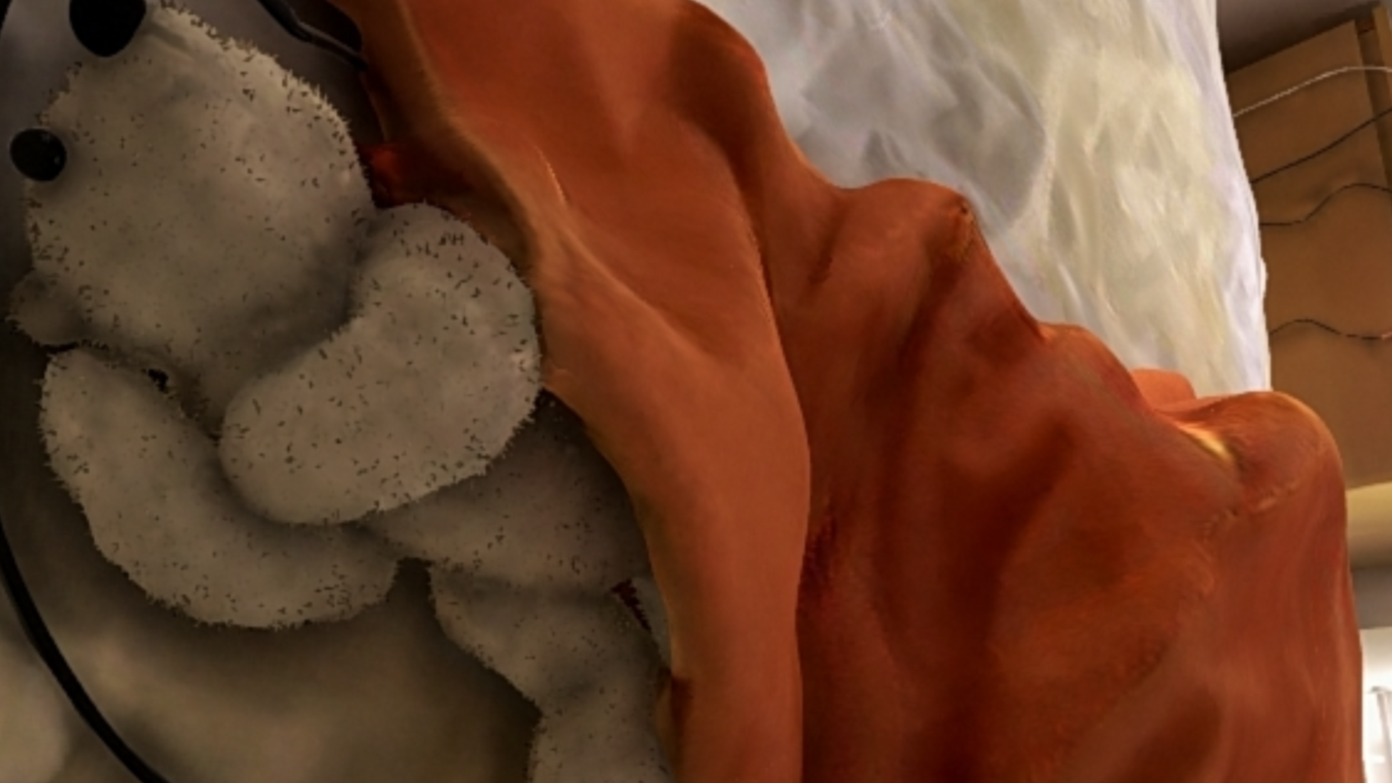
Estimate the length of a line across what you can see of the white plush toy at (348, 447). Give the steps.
Real span: about 16.4 cm
Endpoints: (7, 144), (655, 720)
Span in pixels = sqrt((655 - 7)^2 + (720 - 144)^2) = 867 px
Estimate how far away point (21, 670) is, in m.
0.184
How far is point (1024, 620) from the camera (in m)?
0.302
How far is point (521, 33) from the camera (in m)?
0.271
